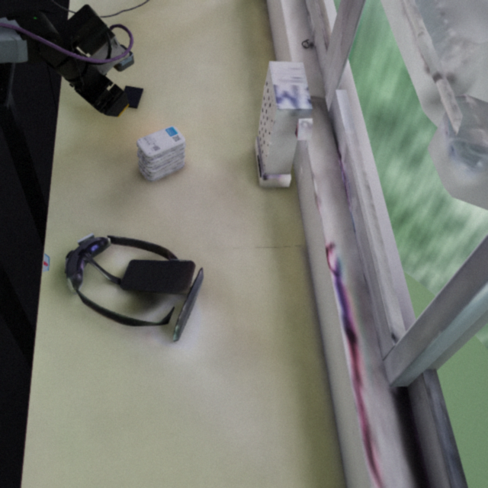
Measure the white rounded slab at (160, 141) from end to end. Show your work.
Actual size ≈ 10.2 cm
Edge pixels: (141, 149), (180, 133)
Apparent size = √((180 − 141)² + (149 − 133)²) = 42 px
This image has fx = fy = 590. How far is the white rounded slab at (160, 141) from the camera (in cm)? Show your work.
Depth = focal length × actual size / apparent size = 590 × 10.2 / 42 = 143.3 cm
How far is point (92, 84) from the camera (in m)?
1.132
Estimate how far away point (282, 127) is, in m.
1.267
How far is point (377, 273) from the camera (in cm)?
106.6
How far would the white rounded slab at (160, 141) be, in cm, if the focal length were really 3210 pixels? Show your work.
Depth = focal length × actual size / apparent size = 3210 × 10.2 / 42 = 779.6 cm
